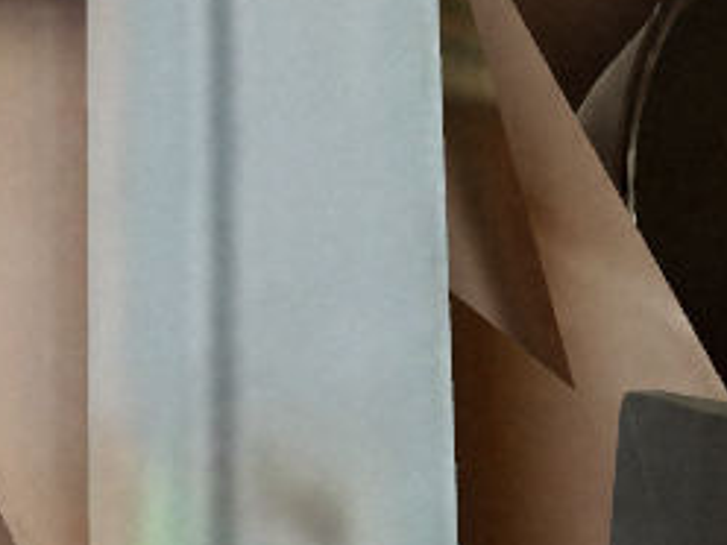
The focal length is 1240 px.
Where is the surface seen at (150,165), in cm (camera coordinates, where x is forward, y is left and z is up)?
(10.7, 1.9, 0.9)

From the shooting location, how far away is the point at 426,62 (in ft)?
0.353

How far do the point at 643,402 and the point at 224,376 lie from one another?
3.8 centimetres

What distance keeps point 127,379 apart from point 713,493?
54 mm

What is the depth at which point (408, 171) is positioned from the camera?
0.351 ft

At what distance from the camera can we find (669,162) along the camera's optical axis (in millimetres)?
189

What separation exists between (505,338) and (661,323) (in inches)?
0.61

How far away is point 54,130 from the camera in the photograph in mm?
118

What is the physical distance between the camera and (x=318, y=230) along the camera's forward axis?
0.350ft

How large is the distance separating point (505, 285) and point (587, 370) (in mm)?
11

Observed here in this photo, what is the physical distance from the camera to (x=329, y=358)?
10.6 cm

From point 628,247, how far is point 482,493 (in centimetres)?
2.8

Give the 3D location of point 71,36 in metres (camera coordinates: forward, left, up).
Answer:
(0.119, 0.029, 0.023)

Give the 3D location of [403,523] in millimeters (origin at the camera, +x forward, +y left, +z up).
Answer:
(105, -3, -21)

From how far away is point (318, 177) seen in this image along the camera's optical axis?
4.21 inches

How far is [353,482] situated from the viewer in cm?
10.6

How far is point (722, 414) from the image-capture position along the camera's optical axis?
6.9 cm
